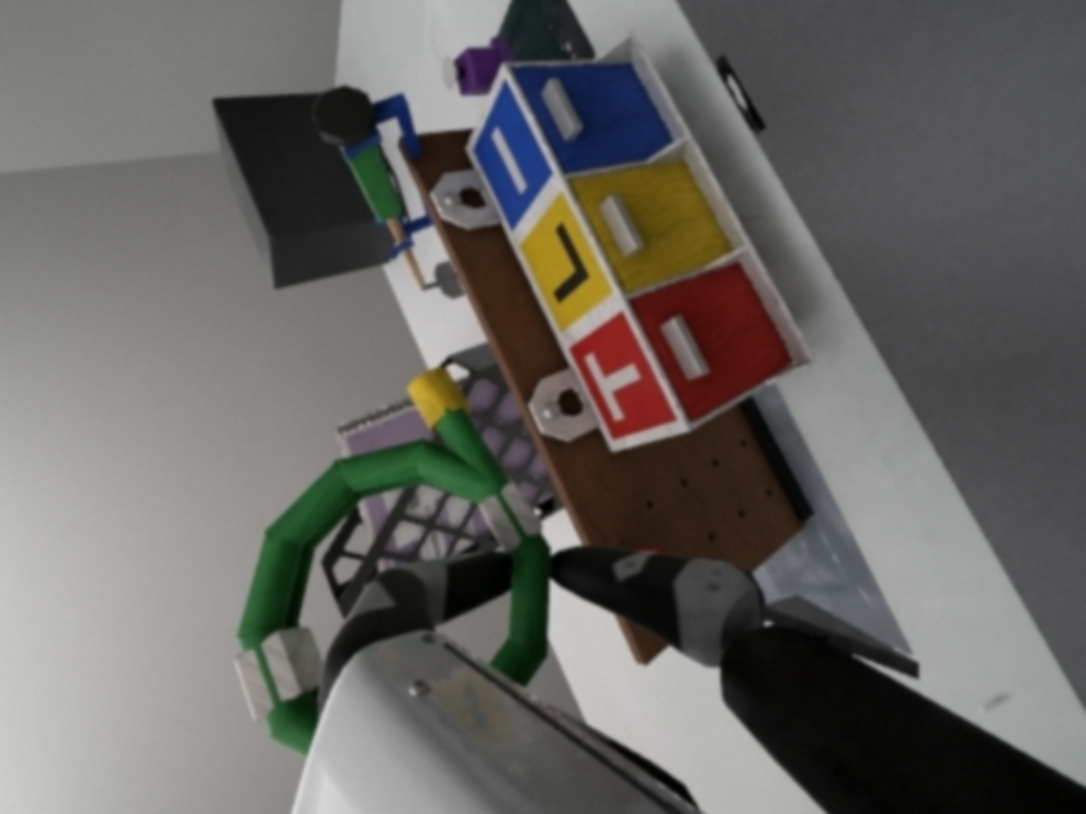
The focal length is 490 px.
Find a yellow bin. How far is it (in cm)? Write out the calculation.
Position in the image: (636, 207)
Edge pixels: (628, 170), (680, 275)
Size in the image = √((680 - 628)² + (275 - 170)²) = 117 px
Real size ≈ 7.2 cm
Depth = focal length × real size / size in the image = 490 × 7.2 / 117 = 30.2 cm
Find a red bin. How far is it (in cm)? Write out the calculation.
Position in the image: (707, 326)
Edge pixels: (685, 279), (741, 390)
Size in the image = √((741 - 685)² + (390 - 279)²) = 124 px
Real size ≈ 7.1 cm
Depth = focal length × real size / size in the image = 490 × 7.1 / 124 = 28.1 cm
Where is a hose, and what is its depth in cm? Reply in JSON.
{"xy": [276, 583], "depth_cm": 13.8}
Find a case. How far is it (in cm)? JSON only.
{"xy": [512, 152], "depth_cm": 30.7}
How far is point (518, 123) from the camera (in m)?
0.293
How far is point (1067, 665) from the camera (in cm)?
27.6
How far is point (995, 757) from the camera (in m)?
0.074
